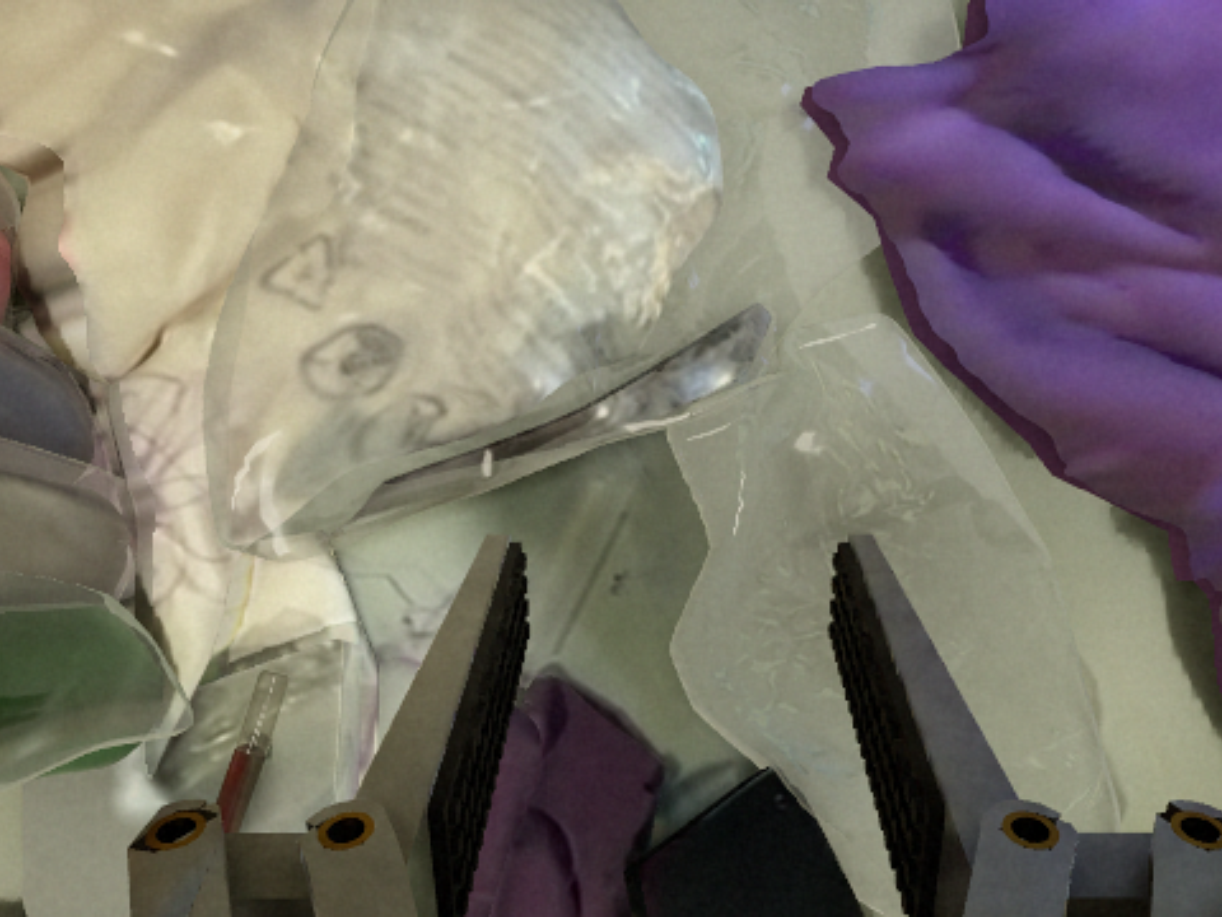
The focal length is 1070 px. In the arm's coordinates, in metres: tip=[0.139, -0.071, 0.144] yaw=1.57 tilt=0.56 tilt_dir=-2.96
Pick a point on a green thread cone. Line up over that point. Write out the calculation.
Green thread cone: pixel (64, 704)
Where the gripper would land: (719, 602)
Error right in the image: about -0.150 m
Error up in the image: about -0.025 m
Image right, in the arm's axes = (cos(yaw), sin(yaw)) = (cos(1.57), sin(1.57)) = (0.001, 1.000)
Image up, in the arm's axes = (-sin(yaw), cos(yaw)) = (-1.000, 0.001)
Move = error right * image right + error up * image up = -0.150 * (0.001, 1.000) + (-0.025) * (-1.000, 0.001) = (0.025, -0.150) m
Goal = tip + move = (0.139, -0.071) + (0.025, -0.150) = (0.164, -0.221) m
Distance to move = sqrt(0.025^2 + (-0.150)^2) = 0.152 m
Lined up before the move (within 0.02 m)? 0.152 >= 0.02, so no
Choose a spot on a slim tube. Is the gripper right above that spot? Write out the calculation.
Slim tube: pixel (260, 722)
Where the gripper would land: (719, 602)
Error right in the image: about -0.131 m
Error up in the image: about -0.033 m
Image right, in the arm's axes = (cos(yaw), sin(yaw)) = (cos(1.57), sin(1.57)) = (0.001, 1.000)
Image up, in the arm's axes = (-sin(yaw), cos(yaw)) = (-1.000, 0.001)
Move = error right * image right + error up * image up = -0.131 * (0.001, 1.000) + (-0.033) * (-1.000, 0.001) = (0.033, -0.131) m
Goal = tip + move = (0.139, -0.071) + (0.033, -0.131) = (0.172, -0.202) m
Distance to move = sqrt(0.033^2 + (-0.131)^2) = 0.135 m
Lined up (within 0.02 m)? 0.135 >= 0.02, so no
